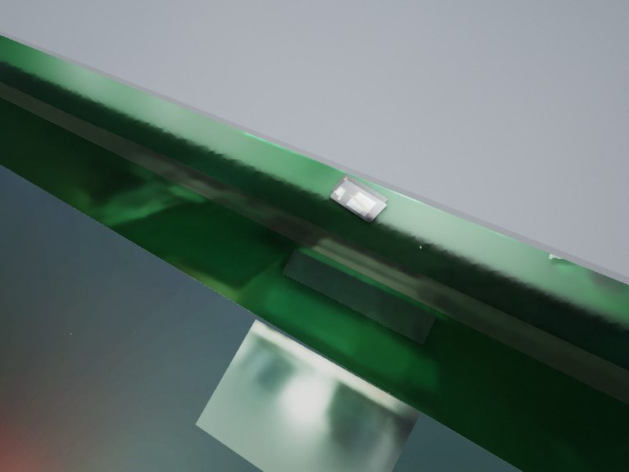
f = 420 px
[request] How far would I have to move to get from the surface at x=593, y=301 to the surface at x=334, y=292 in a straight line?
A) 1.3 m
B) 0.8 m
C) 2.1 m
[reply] B) 0.8 m
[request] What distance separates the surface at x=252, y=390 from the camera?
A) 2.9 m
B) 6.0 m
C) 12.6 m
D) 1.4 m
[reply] D) 1.4 m
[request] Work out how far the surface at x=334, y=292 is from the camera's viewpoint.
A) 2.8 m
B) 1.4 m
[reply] B) 1.4 m
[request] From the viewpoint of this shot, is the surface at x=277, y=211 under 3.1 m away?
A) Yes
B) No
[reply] A) Yes
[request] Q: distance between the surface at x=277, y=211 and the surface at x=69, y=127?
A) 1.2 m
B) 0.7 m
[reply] A) 1.2 m
